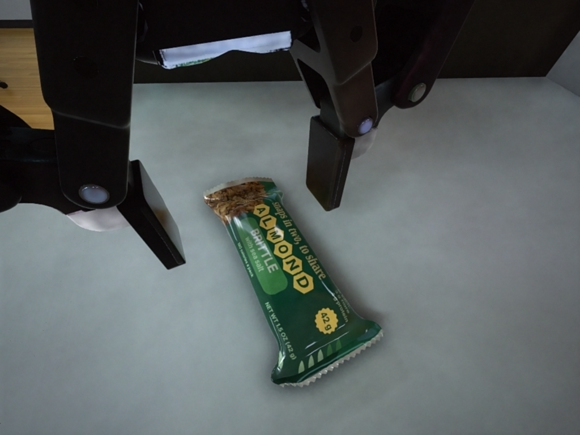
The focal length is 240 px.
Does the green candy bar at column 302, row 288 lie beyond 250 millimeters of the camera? Nope.
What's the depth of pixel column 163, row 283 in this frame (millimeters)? 148 millimeters.
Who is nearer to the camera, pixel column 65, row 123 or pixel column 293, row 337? Pixel column 65, row 123.
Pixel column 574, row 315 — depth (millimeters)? 135 millimeters.
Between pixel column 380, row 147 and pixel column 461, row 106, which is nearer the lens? Pixel column 380, row 147.
